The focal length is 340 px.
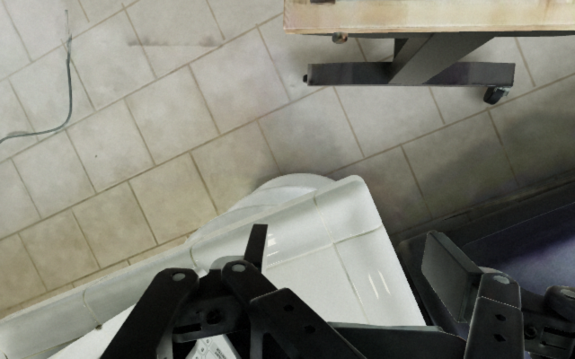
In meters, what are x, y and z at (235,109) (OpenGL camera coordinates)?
(-0.199, 0.268, -1.295)

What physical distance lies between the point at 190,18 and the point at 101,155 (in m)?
0.669

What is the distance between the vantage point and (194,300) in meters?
0.105

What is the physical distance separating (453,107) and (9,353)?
1292mm

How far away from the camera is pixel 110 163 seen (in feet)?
4.610

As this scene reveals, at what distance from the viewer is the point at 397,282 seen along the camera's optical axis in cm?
35.0

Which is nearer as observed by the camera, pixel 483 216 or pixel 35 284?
pixel 483 216

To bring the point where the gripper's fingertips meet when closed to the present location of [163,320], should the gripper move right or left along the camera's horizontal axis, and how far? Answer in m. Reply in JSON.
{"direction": "left", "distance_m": 0.060}

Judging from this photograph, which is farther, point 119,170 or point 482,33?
point 119,170

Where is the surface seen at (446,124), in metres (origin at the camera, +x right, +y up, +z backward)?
(0.561, 0.195, -1.189)

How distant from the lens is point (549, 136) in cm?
114.5

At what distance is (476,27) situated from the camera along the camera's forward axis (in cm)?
50.0

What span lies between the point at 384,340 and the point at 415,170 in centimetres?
122.1

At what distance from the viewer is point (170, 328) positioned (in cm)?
8.9

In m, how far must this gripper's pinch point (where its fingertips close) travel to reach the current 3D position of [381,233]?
0.193

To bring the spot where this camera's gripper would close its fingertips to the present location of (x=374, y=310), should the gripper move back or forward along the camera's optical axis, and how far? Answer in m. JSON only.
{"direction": "forward", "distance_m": 0.193}

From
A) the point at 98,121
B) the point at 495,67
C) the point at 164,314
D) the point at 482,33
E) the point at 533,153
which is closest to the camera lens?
the point at 164,314

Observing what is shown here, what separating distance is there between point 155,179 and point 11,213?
0.726m

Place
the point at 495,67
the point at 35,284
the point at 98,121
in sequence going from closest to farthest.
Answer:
the point at 495,67
the point at 98,121
the point at 35,284

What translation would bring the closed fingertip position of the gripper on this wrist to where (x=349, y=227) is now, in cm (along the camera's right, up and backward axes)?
(3.8, -2.0, -18.3)

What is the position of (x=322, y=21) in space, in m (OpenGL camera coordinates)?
(0.054, 0.246, -0.525)

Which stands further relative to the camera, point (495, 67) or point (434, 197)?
point (434, 197)

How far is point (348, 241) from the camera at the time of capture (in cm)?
35.6

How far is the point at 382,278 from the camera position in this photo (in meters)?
0.352

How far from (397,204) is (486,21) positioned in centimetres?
83.4

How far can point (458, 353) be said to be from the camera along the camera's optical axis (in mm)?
86

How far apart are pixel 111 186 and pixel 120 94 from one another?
38.2cm
